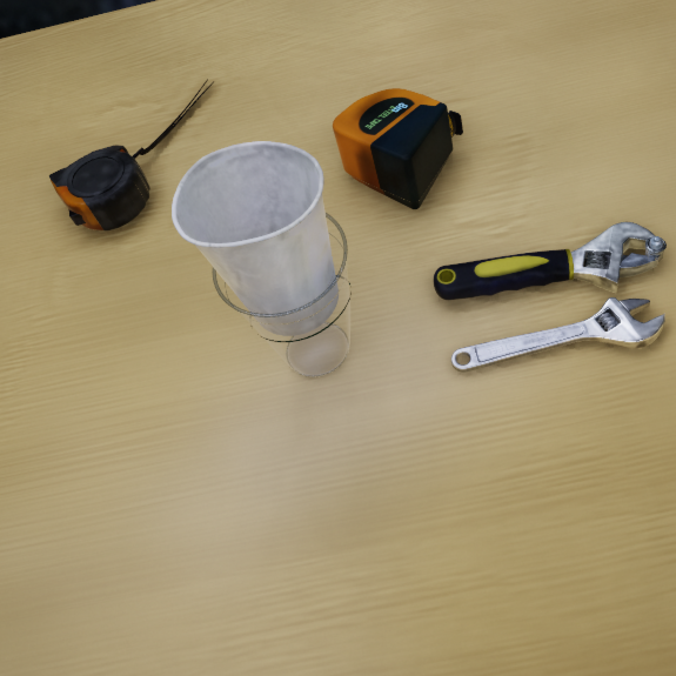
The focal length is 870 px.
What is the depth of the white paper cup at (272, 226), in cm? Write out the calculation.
True size: about 8.4 cm
Endpoints: (183, 237), (326, 220)
Apparent size = sqrt((326 - 183)^2 + (237 - 220)^2) = 144 px
Distance from the camera = focal length * true size / apparent size = 870 * 8.4 / 144 = 50.8 cm
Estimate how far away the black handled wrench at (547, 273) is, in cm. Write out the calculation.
True size: about 16.3 cm
Endpoints: (445, 299), (666, 245)
Apparent size = sqrt((666 - 445)^2 + (299 - 245)^2) = 228 px
Distance from the camera = focal length * true size / apparent size = 870 * 16.3 / 228 = 62.2 cm
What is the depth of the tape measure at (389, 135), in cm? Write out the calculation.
True size: about 9.2 cm
Endpoints: (344, 110), (443, 166)
Apparent size = sqrt((443 - 344)^2 + (166 - 110)^2) = 114 px
Distance from the camera = focal length * true size / apparent size = 870 * 9.2 / 114 = 70.2 cm
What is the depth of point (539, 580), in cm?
52.9
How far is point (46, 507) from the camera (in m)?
0.614
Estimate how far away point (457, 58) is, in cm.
79.8
